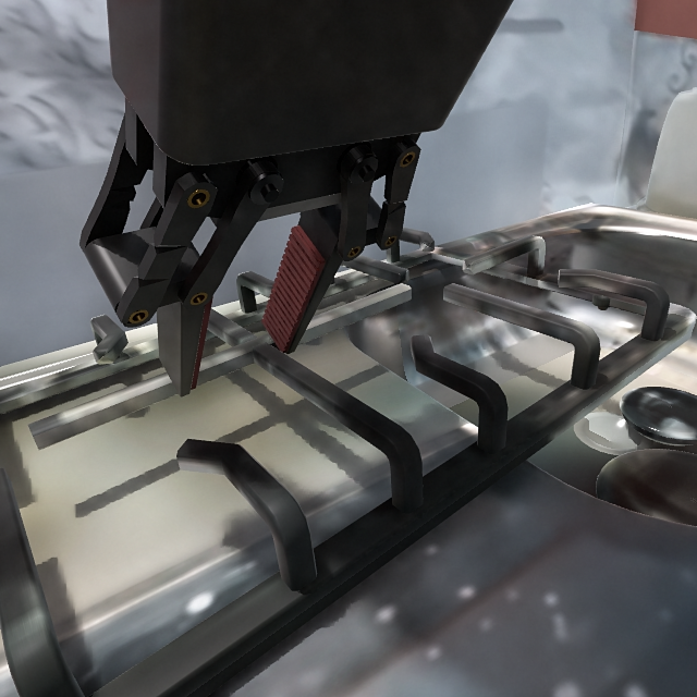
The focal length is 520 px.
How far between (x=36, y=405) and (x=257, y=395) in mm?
138

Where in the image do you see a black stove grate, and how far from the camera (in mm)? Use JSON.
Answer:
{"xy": [161, 673], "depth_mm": 150}

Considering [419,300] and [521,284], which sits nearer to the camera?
[419,300]

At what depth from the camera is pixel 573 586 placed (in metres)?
0.182

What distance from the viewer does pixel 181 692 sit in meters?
0.149

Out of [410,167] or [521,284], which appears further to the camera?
[521,284]

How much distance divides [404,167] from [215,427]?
0.579ft

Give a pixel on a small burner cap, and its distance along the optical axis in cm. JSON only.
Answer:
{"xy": [664, 406], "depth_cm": 41.3}

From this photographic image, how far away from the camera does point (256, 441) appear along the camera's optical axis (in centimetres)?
26.9

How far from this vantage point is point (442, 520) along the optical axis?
20.9 centimetres

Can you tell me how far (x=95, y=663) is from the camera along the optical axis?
0.170m

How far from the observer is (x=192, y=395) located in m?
0.316

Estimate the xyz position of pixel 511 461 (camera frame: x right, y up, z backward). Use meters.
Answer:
(0.071, -0.049, -0.229)

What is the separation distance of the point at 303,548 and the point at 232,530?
0.062 meters

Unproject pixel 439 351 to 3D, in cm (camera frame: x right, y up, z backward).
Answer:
(8.9, -0.3, -51.0)

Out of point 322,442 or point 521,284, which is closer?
point 322,442

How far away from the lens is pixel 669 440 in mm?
394

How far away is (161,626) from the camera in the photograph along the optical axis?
18.0 cm

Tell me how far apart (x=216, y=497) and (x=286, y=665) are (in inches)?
3.46
